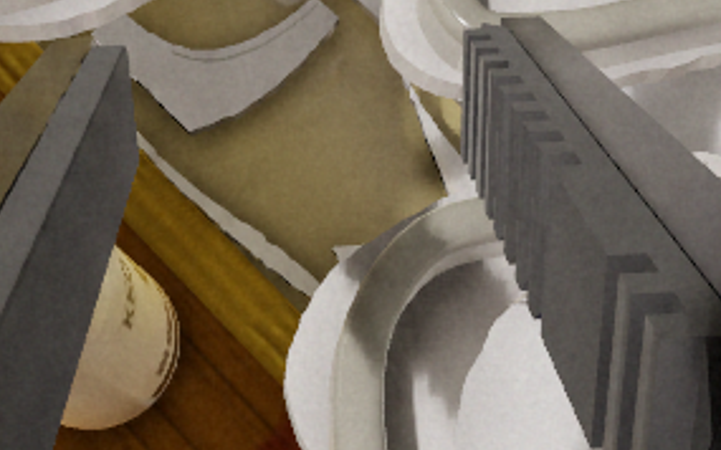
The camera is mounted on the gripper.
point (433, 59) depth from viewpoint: 15.4 centimeters.
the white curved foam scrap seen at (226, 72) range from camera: 35.6 centimeters.
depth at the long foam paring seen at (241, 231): 34.0 centimeters.
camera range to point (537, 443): 31.1 centimeters.
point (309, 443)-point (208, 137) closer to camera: Point (309, 443).
